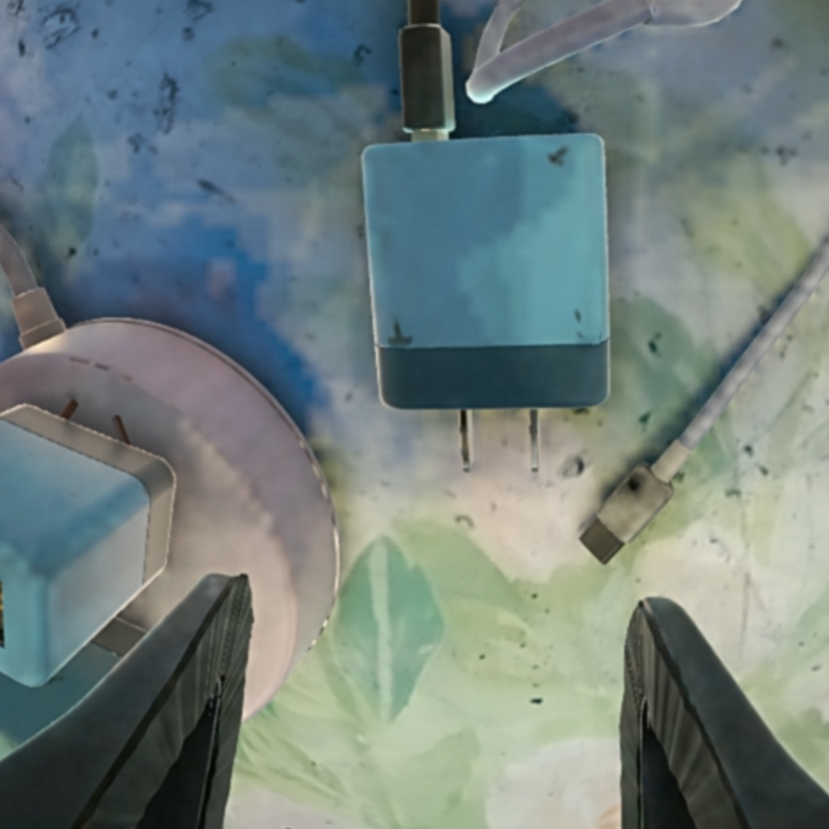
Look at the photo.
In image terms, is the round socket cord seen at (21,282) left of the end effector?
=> yes
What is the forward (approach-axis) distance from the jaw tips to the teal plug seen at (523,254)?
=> about 5 cm
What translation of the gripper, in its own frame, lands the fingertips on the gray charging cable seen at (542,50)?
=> right by 1 cm, then up by 7 cm, then forward by 1 cm
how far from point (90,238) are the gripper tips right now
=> about 12 cm
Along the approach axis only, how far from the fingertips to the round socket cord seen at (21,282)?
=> about 7 cm
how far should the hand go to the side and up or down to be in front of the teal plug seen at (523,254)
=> right by 1 cm, then up by 3 cm
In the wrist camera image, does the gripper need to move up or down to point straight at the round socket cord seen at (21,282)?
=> up
